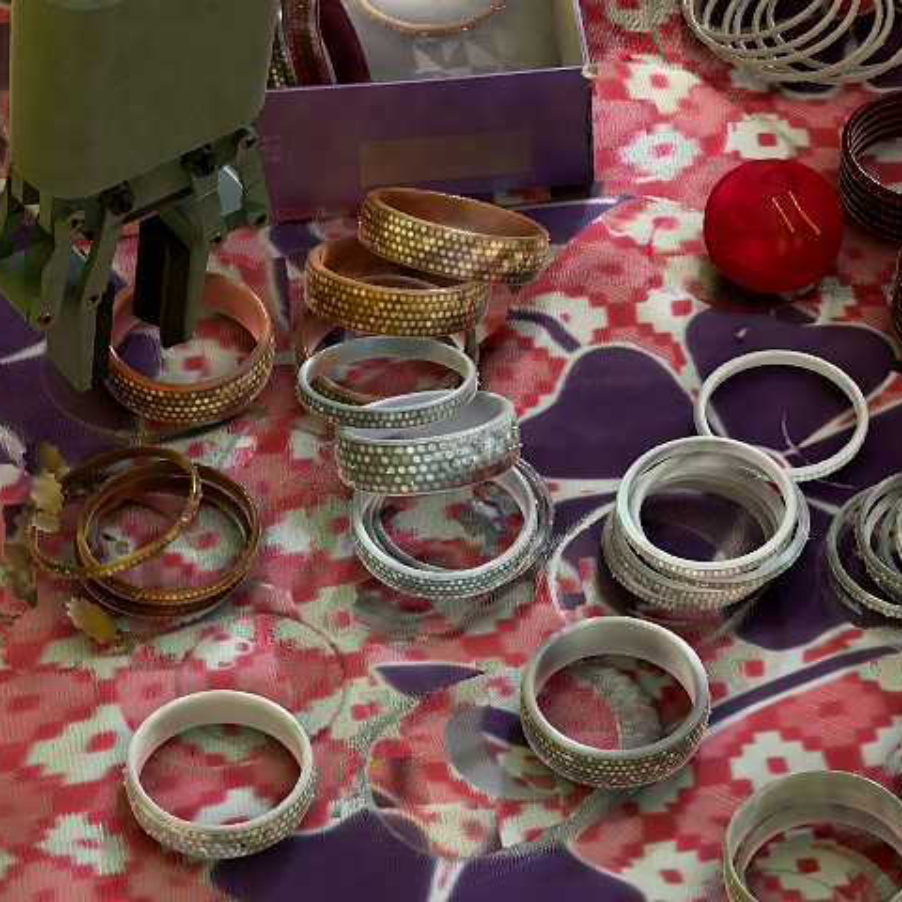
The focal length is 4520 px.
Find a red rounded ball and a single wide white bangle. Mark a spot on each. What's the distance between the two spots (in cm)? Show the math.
Red rounded ball: pixel (790, 228), depth ≈ 168.8 cm
Single wide white bangle: pixel (237, 842), depth ≈ 152.2 cm
Gap across the image ≈ 28.9 cm
Depth gap = 168.8 - 152.2 = 16.6 cm
Total distance = sqrt(gap across the image^2 + depth gap^2) = sqrt(28.9^2 + 16.6^2) = 33.3 cm
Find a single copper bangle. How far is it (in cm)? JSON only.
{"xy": [130, 386], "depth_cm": 165.6}
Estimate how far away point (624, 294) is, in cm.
171.7
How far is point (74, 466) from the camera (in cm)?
164.9
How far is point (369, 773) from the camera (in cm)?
155.7
